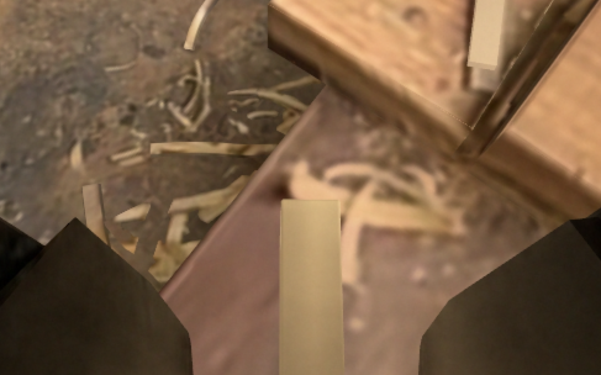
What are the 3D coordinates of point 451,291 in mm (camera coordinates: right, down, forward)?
(27, 18, 114)

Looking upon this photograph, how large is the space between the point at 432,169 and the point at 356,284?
0.026 metres

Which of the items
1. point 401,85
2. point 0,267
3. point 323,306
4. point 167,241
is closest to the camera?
point 0,267

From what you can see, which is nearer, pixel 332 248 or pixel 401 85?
pixel 332 248

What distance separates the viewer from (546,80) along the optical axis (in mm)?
102

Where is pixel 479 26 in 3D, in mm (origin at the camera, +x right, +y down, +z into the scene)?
(30, -27, 108)

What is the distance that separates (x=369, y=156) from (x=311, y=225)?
1.51 inches

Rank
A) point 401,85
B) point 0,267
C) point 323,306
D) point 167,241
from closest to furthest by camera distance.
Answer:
point 0,267
point 323,306
point 401,85
point 167,241

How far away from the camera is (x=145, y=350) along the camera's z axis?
71 mm

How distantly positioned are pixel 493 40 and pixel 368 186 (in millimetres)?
33

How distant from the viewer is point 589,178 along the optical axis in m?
0.098

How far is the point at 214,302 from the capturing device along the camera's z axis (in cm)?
11.2

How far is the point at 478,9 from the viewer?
0.109m

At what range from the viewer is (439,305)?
0.113 m

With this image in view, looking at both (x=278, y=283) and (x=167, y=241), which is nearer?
(x=278, y=283)

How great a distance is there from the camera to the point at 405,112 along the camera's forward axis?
0.376 feet

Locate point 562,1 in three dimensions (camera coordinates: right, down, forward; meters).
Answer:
(0.053, -0.038, 0.131)

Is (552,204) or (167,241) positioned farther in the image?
(167,241)

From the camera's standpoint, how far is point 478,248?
0.116 metres

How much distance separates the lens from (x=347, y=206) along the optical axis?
0.386 feet

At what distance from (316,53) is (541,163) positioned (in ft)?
0.141

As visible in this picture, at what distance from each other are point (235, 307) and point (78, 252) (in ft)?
0.208
